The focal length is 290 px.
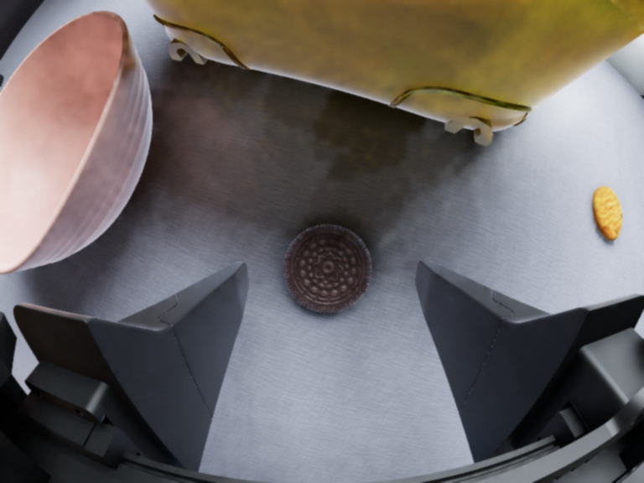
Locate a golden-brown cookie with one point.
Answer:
[605,208]

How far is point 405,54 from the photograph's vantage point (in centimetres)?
9.1

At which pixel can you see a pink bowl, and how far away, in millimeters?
(70,152), 147 millimeters

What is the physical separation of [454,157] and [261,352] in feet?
0.510

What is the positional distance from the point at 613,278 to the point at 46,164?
17.47 inches

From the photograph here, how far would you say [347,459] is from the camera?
0.442 feet

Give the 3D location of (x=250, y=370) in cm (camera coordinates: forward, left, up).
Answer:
(14.1, 3.9, -6.9)

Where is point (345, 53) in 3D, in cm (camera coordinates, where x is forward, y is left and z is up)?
(10.2, -1.0, 7.9)

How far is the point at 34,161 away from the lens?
0.129m

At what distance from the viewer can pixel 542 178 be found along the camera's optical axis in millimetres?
152

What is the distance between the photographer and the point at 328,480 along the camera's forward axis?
0.436ft

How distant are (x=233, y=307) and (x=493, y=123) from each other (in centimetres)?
14.6

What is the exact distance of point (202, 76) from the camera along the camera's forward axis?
16.1 cm

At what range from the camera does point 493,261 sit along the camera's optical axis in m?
0.147

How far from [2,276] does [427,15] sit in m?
0.358

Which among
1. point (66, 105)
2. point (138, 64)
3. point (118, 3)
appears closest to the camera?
point (138, 64)

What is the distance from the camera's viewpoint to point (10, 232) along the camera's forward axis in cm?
10.3

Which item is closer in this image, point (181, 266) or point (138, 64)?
point (138, 64)

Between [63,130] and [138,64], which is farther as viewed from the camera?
[63,130]

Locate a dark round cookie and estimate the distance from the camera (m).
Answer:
(332,277), 0.137 m
